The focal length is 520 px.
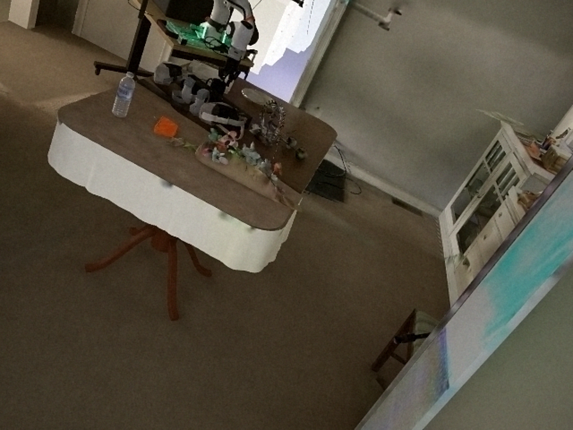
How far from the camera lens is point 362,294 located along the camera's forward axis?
11.148ft

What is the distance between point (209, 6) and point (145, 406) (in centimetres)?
276.6

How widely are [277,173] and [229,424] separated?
3.664 feet

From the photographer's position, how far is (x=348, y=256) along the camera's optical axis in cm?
371.6

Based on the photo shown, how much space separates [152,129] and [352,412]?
1625 millimetres

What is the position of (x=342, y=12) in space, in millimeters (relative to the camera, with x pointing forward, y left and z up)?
(4378, -469, 1700)

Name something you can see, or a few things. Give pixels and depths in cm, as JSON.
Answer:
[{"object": "flat orange block", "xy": [160, 129], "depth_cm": 228.3}, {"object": "water bottle", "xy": [118, 107], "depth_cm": 220.8}, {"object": "vr controller", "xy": [185, 97], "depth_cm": 262.6}, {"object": "decorative ornament", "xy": [260, 135], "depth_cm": 265.0}, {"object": "artificial flowers", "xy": [259, 173], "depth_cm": 221.6}, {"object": "vr headset", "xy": [207, 115], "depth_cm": 249.8}]

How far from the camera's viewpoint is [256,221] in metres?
2.009

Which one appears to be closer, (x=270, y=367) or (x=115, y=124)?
(x=115, y=124)

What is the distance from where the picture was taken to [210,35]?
3.378m

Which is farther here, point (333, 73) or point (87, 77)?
point (333, 73)

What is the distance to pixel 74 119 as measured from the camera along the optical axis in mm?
2065

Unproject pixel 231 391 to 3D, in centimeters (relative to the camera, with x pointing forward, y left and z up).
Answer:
(232.7, 24.5, -78.4)

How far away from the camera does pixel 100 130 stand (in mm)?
2080

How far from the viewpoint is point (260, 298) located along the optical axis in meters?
2.930

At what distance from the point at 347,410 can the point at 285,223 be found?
4.974 ft

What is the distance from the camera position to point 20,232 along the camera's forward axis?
256.5cm

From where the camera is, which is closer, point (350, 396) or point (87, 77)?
point (350, 396)
